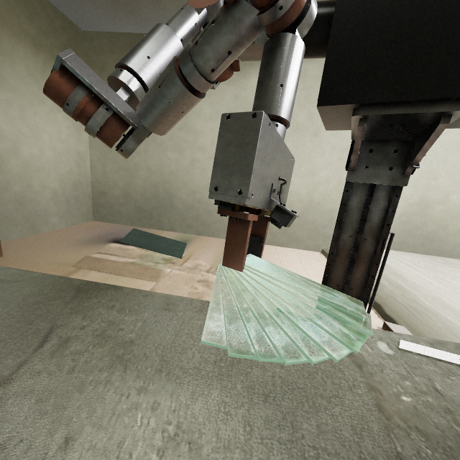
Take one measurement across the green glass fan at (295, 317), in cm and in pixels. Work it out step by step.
Real size ~ 14.7 cm
Edges: (210, 298), (372, 335)
Size in pixels = sqrt((372 - 210)**2 + (335 - 298)**2) = 166 px
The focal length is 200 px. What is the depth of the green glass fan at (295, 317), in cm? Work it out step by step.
Distance = focal length * real size / size in pixels = 200 * 14.7 / 166 = 17.7 cm
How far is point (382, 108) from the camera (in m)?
0.359
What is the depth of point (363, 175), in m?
0.558
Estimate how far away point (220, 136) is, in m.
0.197
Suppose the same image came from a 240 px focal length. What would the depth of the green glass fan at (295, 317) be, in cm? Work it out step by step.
Distance = focal length * real size / size in pixels = 240 * 14.7 / 166 = 21.3 cm
